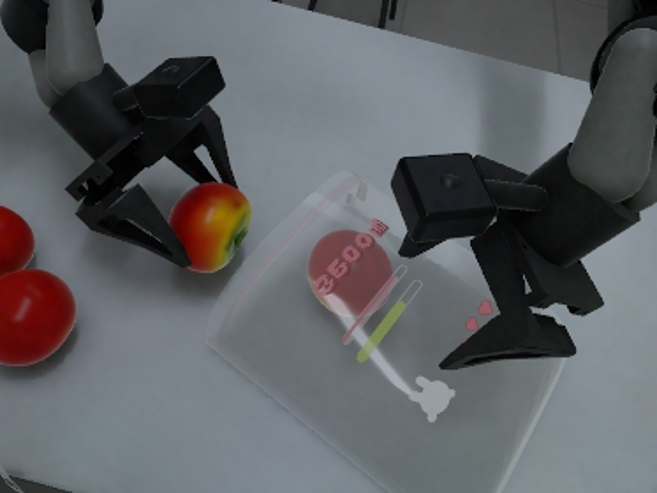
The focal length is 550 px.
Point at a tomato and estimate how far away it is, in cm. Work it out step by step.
Location: (219, 208)
Opposite edges: (197, 186), (229, 260)
Size in pixels = √((229 - 197)² + (260 - 186)²) = 81 px
Actual size ≈ 6.2 cm
Depth = focal length × actual size / size in pixels = 550 × 6.2 / 81 = 42.1 cm
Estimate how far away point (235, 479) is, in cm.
39.4
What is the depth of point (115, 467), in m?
0.387
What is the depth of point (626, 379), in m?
0.485
